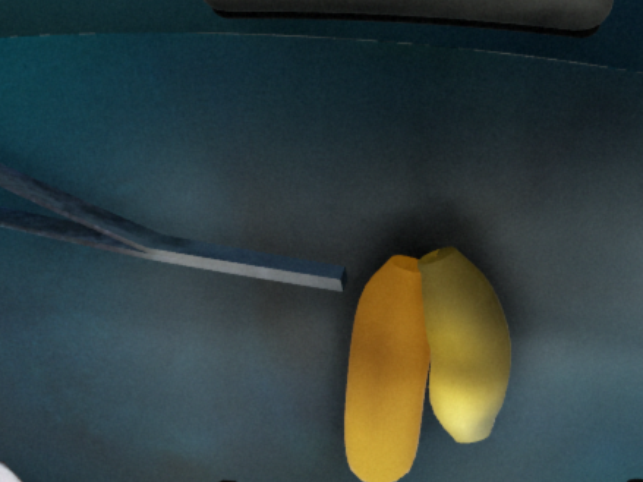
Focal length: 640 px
As the crow flies, the dark grey tweezers at (161, 246) to the spot at pixel (489, 334) is 8 cm.
The spot at pixel (391, 466) lies at roughly 15 cm from the camera.
The distance from the camera to the dark grey tweezers at (161, 246) comes out to 15 cm.
Comparing the spot at pixel (489, 334) and the spot at pixel (15, 478), the more distant object is the spot at pixel (15, 478).
Looking through the camera, the spot at pixel (25, 213) is about 16 cm away.
